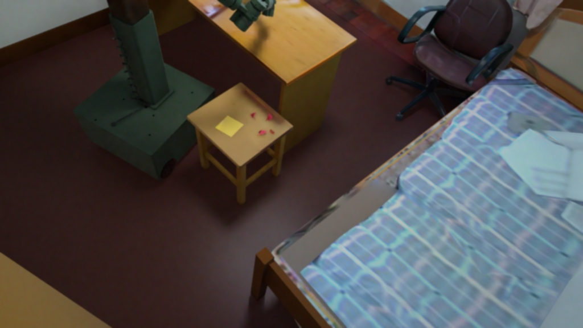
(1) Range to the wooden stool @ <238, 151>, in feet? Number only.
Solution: 6.3
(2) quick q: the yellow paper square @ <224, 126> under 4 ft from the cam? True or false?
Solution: false
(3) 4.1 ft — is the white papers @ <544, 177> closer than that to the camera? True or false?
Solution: false
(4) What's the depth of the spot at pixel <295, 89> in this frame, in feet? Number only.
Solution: 6.6
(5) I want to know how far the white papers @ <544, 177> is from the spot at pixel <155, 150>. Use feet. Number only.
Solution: 6.7
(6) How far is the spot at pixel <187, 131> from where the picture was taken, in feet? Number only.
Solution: 7.4
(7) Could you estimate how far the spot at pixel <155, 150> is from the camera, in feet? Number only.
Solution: 6.8
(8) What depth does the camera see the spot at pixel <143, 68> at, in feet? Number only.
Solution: 6.5
